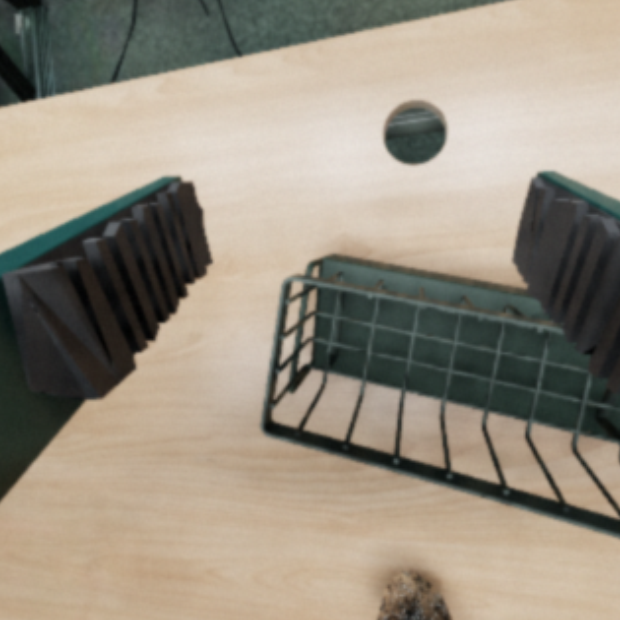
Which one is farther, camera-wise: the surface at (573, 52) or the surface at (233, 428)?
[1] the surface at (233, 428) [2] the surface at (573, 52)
1
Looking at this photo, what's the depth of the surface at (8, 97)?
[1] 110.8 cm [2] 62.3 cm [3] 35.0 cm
1
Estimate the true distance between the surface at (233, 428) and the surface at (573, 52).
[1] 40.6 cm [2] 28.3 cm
1
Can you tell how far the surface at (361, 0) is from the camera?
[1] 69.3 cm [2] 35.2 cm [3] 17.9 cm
1
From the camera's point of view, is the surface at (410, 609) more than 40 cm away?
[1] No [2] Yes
1
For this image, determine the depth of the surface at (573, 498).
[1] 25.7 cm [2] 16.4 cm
1
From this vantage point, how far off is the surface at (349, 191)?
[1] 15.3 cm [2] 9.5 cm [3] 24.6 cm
3
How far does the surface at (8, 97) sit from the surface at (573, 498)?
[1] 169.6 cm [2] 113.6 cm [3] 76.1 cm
1
